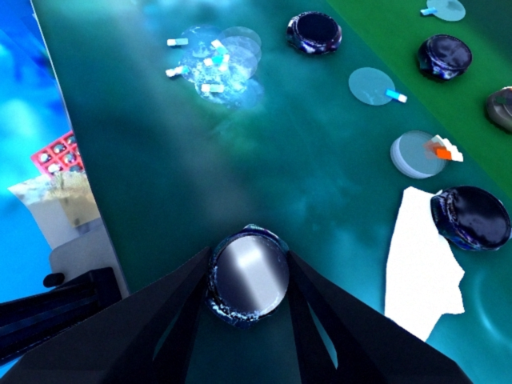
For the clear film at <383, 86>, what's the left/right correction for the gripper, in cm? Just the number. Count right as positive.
+12.4

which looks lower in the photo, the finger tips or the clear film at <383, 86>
the finger tips

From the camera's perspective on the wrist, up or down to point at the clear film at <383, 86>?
up

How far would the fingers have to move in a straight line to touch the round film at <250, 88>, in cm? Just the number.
14.1

